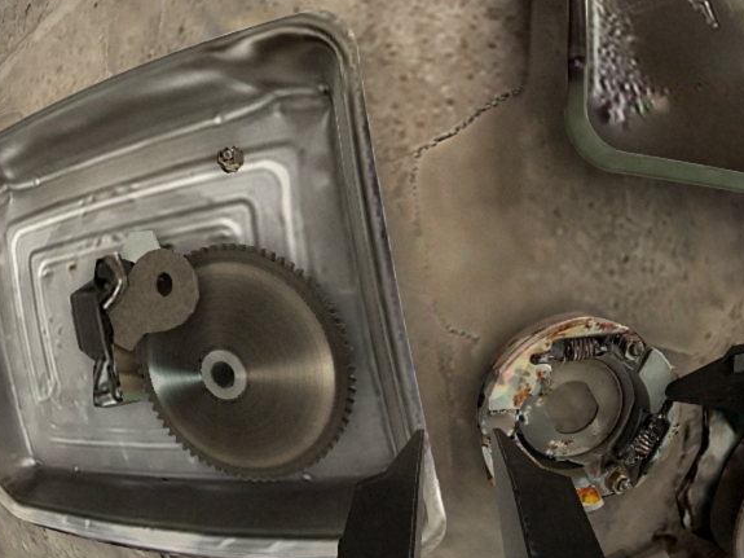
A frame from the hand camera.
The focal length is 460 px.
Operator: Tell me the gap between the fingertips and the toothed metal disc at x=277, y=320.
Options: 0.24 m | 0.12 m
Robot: 0.12 m
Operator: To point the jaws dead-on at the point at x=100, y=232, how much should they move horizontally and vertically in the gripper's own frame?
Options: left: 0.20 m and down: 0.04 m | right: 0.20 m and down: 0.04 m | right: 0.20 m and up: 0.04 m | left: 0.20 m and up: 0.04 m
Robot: left: 0.20 m and up: 0.04 m
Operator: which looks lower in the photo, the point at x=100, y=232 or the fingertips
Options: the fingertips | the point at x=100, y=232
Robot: the fingertips
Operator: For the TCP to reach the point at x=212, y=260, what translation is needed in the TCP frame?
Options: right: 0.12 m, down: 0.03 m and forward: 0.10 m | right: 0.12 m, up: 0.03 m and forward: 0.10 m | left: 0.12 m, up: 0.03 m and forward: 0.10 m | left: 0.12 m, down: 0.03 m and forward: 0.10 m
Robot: left: 0.12 m, up: 0.03 m and forward: 0.10 m
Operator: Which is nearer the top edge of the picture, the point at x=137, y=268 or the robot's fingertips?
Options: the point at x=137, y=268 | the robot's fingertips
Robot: the point at x=137, y=268
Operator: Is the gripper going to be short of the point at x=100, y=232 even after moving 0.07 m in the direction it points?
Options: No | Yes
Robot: Yes
